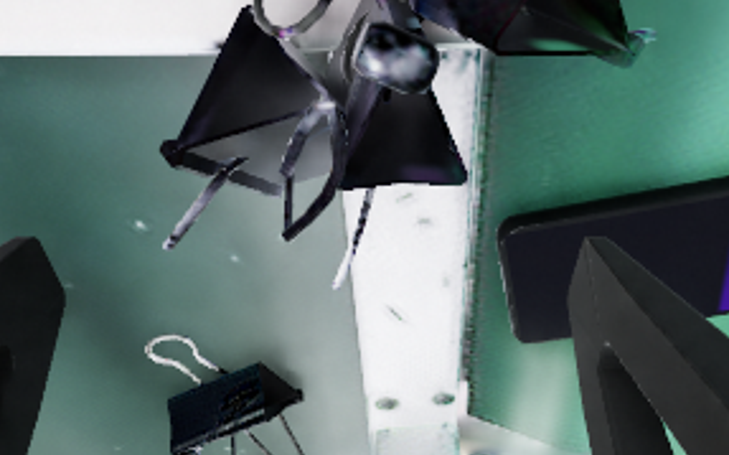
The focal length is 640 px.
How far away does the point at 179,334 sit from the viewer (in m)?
0.262

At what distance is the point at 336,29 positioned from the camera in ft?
0.479

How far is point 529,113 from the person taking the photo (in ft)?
0.628

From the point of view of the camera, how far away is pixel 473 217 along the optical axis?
0.222 meters

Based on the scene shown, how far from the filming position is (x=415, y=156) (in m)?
0.122

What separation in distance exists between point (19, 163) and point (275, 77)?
0.111 m

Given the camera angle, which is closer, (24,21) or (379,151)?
(379,151)

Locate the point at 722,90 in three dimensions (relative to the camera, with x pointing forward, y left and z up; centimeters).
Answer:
(18.5, -10.7, 4.1)

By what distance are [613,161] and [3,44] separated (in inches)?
6.94

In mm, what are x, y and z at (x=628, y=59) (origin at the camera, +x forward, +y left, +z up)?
(105, -45, 29)

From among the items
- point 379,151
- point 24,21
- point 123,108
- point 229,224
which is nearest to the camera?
point 379,151

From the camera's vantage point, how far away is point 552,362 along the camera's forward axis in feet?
0.931

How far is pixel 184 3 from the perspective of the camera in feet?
0.468

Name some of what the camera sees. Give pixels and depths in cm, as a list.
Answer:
- black binder clip (204, 407): 27.8 cm

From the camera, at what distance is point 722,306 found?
242mm

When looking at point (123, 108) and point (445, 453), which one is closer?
point (123, 108)

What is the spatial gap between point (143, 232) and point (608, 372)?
6.89 inches

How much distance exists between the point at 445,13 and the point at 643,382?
0.204 feet
